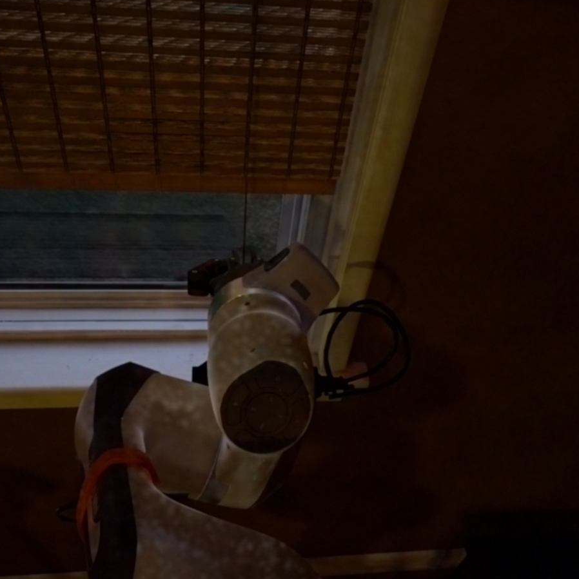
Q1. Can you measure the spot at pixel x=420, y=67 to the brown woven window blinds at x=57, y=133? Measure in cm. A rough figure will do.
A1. 39 cm

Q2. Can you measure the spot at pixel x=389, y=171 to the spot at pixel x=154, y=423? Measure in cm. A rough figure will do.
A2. 39 cm

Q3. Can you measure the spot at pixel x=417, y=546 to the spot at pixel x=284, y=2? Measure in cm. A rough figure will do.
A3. 152 cm

